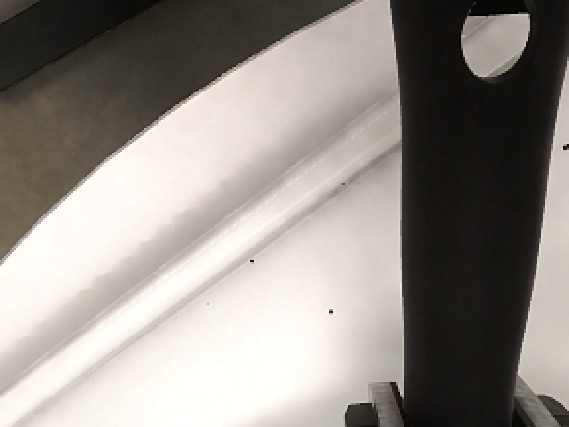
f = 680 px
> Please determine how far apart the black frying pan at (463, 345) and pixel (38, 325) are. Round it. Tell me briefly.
About 20 cm apart.
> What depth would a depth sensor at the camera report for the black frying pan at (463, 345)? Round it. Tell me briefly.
Close to 12 cm.
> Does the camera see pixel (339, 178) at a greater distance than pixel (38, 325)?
no
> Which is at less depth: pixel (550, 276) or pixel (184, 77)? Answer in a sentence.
It's pixel (550, 276).
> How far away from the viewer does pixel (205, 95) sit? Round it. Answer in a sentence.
That's 25 cm.
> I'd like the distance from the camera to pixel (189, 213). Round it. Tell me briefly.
Approximately 26 cm.
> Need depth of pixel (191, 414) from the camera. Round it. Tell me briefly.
Approximately 27 cm.
